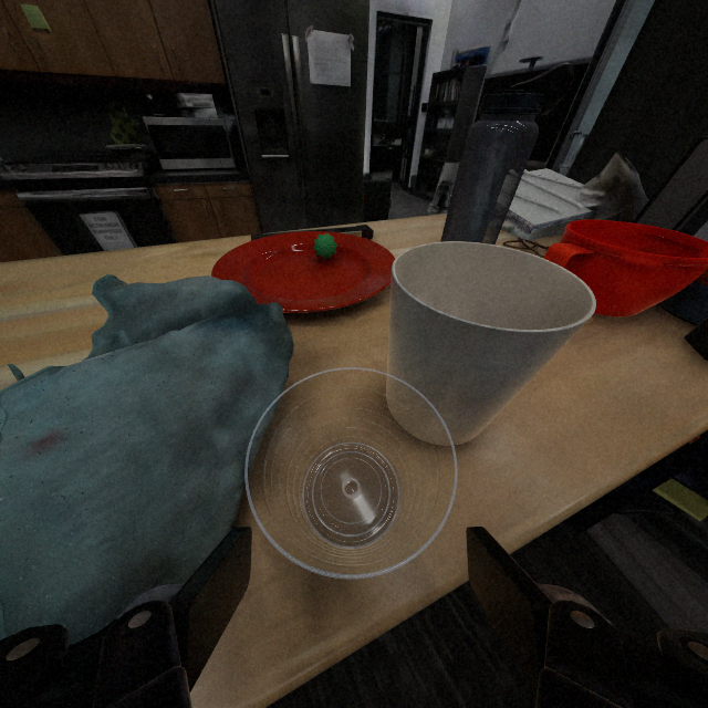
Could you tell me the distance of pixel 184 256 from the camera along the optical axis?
42.6 cm

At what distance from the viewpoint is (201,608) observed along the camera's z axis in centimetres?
6.7

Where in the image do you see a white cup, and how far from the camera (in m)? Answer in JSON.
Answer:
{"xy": [492, 304], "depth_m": 0.181}

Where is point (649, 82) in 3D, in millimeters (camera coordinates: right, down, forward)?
(754, -692, 631)

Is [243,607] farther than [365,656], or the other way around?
[365,656]

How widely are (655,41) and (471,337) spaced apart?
1140 mm

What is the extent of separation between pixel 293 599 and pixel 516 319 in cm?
21.0

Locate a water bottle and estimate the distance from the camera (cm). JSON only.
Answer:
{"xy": [498, 165], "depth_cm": 33.4}

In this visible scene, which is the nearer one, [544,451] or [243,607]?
[243,607]

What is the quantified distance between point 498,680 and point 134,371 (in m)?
1.213

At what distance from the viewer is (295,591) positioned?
0.419ft

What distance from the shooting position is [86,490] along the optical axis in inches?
3.93

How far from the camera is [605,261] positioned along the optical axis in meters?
0.270

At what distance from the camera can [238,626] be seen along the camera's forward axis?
0.119 m

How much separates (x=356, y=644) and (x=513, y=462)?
5.55 inches

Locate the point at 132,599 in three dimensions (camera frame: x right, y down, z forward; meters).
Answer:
(-0.088, 0.097, 0.098)

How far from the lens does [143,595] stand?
2.70 inches

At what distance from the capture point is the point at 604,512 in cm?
82.1

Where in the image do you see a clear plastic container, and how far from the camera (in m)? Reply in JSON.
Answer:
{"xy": [363, 485], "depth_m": 0.162}

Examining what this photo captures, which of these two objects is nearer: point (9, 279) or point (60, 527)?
point (60, 527)
